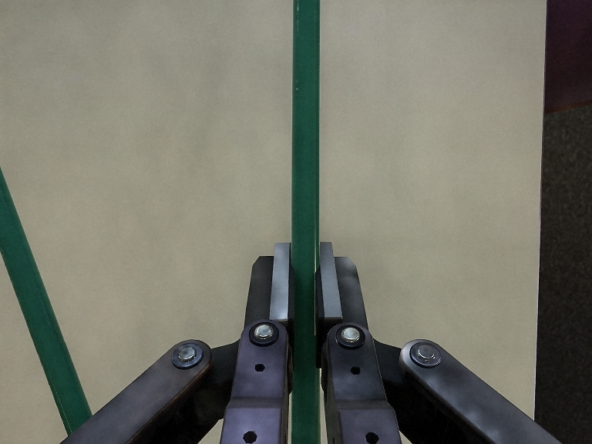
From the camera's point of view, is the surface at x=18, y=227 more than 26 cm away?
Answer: No
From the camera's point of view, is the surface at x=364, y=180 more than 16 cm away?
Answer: Yes
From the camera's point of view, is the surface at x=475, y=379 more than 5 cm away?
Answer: Yes
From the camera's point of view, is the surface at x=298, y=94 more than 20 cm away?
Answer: No
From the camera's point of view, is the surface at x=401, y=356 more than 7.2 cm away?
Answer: Yes
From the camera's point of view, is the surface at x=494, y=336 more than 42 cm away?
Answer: No
